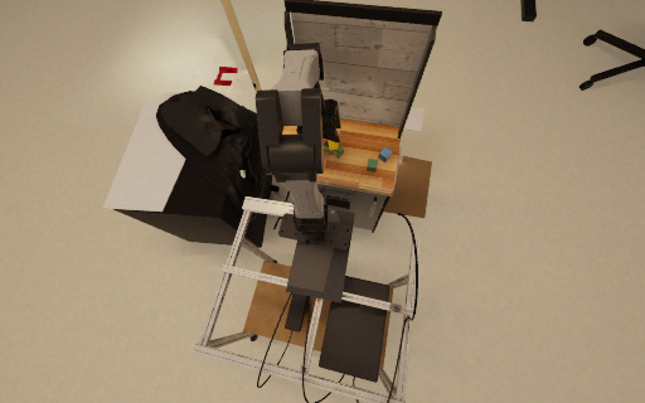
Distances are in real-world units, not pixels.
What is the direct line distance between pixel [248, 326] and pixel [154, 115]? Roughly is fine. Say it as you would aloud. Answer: Eighty-nine centimetres
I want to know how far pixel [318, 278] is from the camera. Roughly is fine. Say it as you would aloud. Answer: Seventy-three centimetres
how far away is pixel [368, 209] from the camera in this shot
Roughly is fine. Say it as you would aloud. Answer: One hundred four centimetres
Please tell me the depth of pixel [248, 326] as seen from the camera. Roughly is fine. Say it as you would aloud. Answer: One hundred five centimetres
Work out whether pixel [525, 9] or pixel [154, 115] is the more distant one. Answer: Pixel [525, 9]
